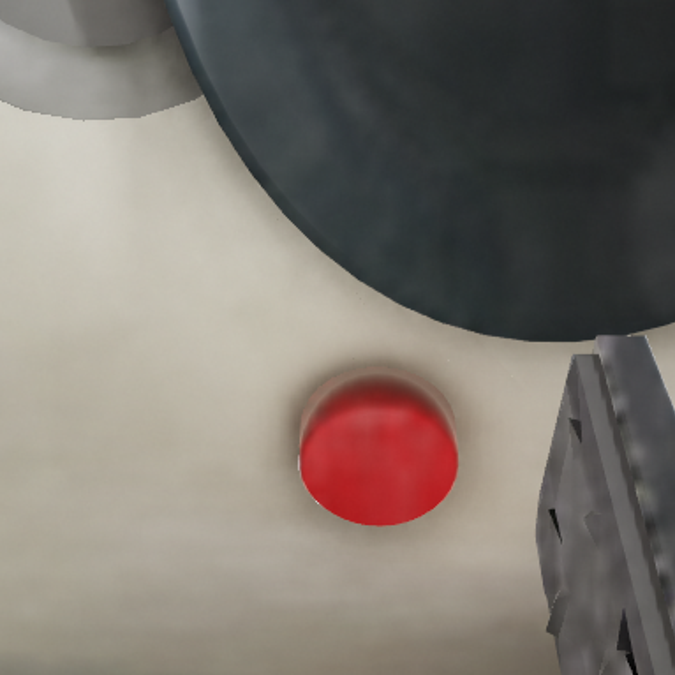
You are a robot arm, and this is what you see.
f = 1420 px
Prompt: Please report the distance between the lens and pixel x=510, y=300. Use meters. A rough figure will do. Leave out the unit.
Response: 0.28

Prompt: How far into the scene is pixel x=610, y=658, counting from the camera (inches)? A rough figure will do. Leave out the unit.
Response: 4

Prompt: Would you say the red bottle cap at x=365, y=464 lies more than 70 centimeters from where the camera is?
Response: No

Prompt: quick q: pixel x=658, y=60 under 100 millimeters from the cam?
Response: No

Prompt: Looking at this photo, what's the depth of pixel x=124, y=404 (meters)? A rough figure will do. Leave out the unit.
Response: 0.31

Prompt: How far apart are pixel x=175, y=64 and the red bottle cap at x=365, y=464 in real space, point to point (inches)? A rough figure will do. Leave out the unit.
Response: 4

